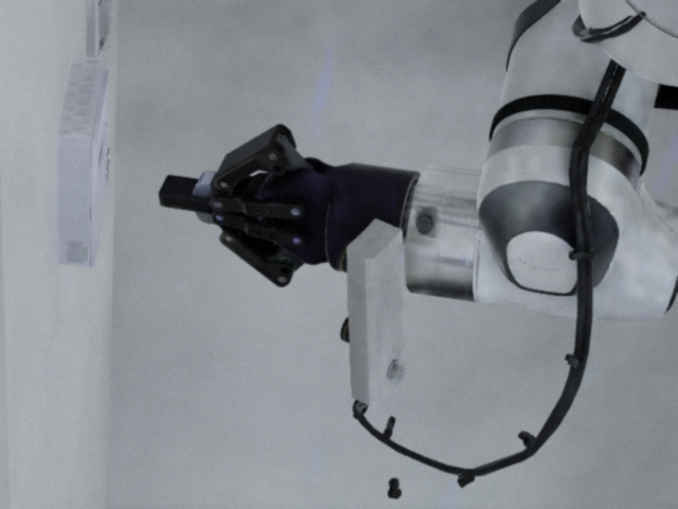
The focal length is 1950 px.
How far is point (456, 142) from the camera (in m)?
1.715
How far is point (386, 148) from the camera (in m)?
1.722
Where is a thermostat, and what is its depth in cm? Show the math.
Pixel: (82, 230)
Edges: (80, 266), (84, 57)
Size in pixels = sqrt((84 - 80)**2 + (266 - 57)**2) = 209 px
Physical size ~ 13.9 cm
Depth = focal length * physical size / size in pixels = 1950 * 13.9 / 209 = 129.7 cm
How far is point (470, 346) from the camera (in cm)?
188.9
